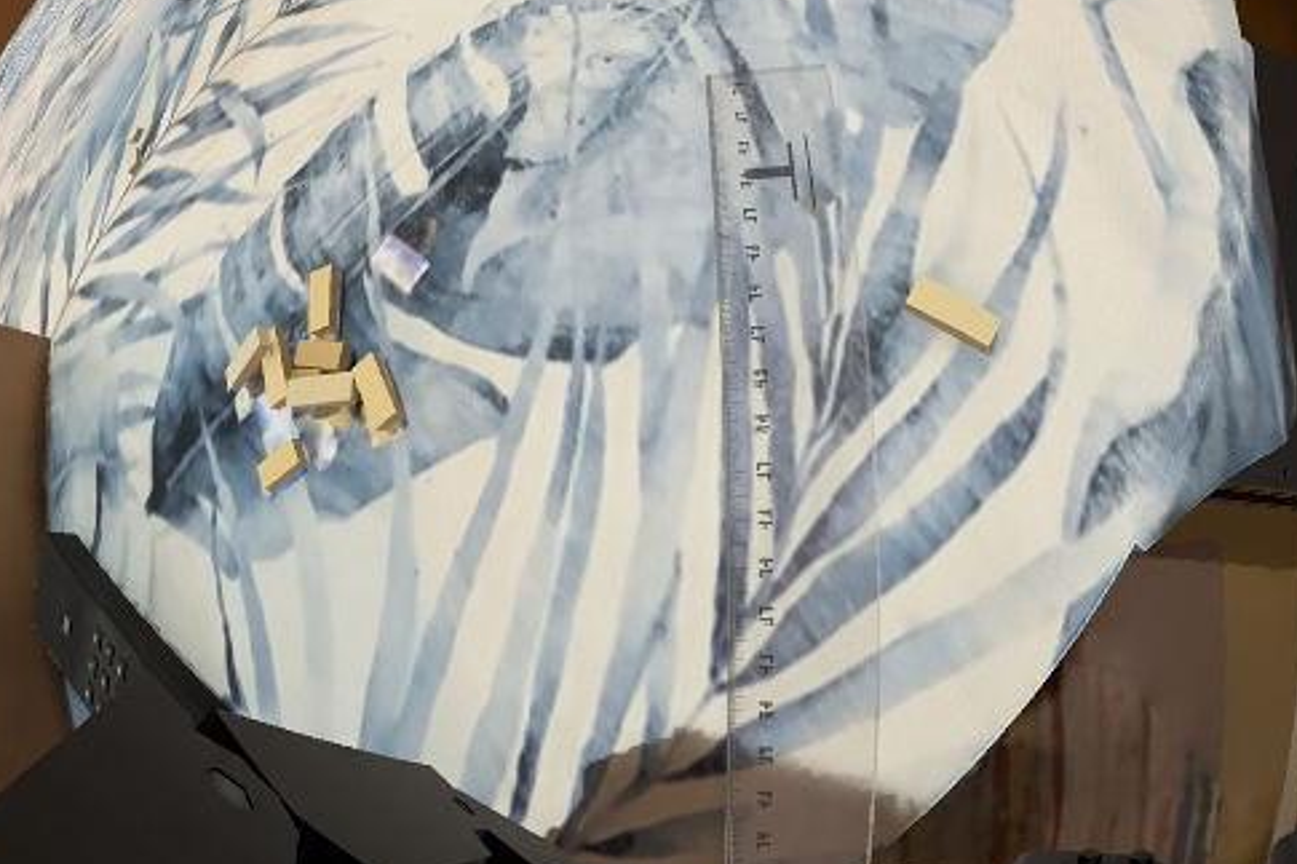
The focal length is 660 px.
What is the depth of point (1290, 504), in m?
0.447
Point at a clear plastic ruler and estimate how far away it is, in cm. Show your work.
Position in the image: (784, 333)
Opposite edges: (727, 610), (879, 609)
Span in pixels = sqrt((879 - 727)**2 + (610 - 609)**2) = 152 px
True span ~ 2.9 cm
Depth = focal length * true span / span in pixels = 660 * 2.9 / 152 = 12.6 cm
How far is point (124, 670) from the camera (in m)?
0.152
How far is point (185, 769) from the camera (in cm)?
3.1
